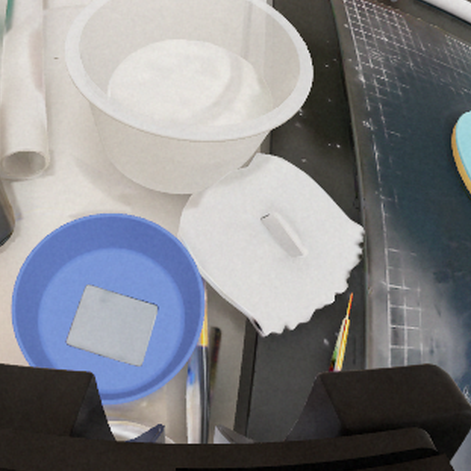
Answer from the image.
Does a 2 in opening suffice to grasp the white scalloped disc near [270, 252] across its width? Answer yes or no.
No.

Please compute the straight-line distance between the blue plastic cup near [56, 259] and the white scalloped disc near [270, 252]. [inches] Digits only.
3.8

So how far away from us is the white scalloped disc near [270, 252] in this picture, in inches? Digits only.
7.2

